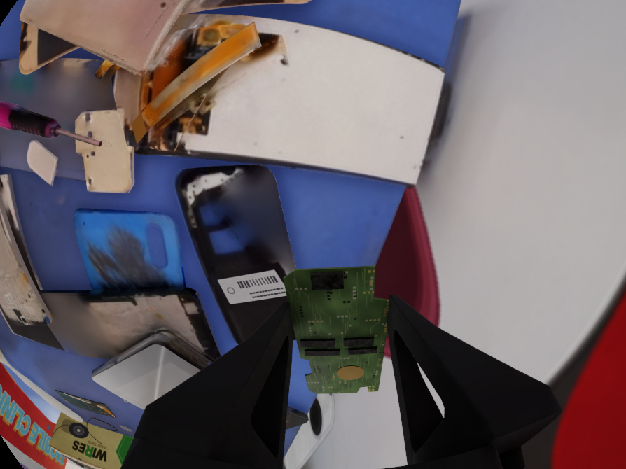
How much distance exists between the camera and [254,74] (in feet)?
0.35

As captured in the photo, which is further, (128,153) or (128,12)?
(128,153)

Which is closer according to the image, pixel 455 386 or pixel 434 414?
pixel 455 386

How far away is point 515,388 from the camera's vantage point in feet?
0.12

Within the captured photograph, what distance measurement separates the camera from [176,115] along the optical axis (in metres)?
0.11

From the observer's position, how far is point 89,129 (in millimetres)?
101

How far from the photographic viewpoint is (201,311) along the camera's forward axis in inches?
6.31

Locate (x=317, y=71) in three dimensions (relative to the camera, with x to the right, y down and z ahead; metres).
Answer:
(0.001, -0.078, 0.111)

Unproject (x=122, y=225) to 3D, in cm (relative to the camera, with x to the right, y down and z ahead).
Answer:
(-11.4, -0.5, 13.1)

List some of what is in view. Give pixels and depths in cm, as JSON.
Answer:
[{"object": "green circuit board", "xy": [336, 351], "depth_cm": 12.0}]

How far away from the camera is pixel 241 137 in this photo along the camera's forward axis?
121 mm

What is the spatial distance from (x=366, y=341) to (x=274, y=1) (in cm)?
16.0

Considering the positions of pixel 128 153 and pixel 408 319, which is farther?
pixel 128 153

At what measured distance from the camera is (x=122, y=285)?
149 millimetres

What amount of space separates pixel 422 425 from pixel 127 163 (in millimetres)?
174

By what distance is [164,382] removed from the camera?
0.18 meters

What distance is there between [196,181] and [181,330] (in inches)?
4.23
